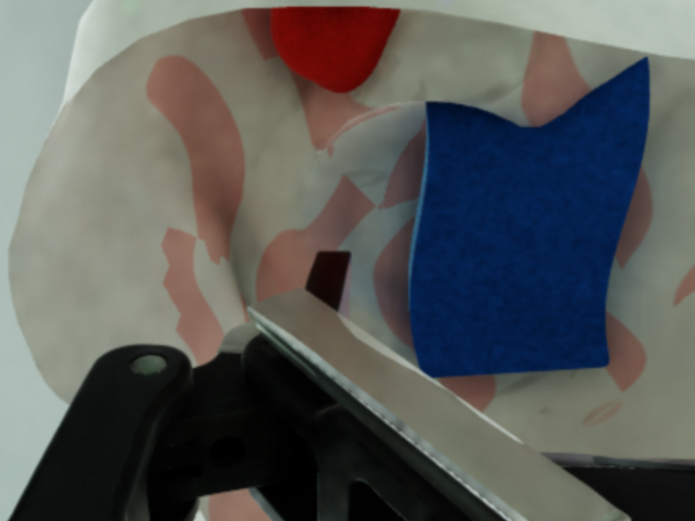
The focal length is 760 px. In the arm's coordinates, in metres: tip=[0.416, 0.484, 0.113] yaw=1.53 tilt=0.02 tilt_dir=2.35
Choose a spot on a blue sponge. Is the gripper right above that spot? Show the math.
Blue sponge: at (539, 199)
Going straight down, the gripper lands at: (498, 198)
Offset right in the picture ≈ 0.013 m
Offset up in the picture ≈ 0.000 m
Picture right, in the arm's axes = (cos(yaw), sin(yaw)) = (cos(1.53), sin(1.53)) = (0.041, 0.999)
Picture up, in the arm's axes = (-sin(yaw), cos(yaw)) = (-0.999, 0.041)
Move = offset right · picture right + offset up · picture up = 0.013 · (0.041, 0.999) + 0.000 · (-0.999, 0.041) = (0.001, 0.013) m
Goal = tip + move = (0.416, 0.484) + (0.001, 0.013) = (0.417, 0.497) m
Length of the move = √(0.001² + 0.013²) = 0.013 m
Lined up (within 0.02 m)? 0.013 < 0.02, so yes
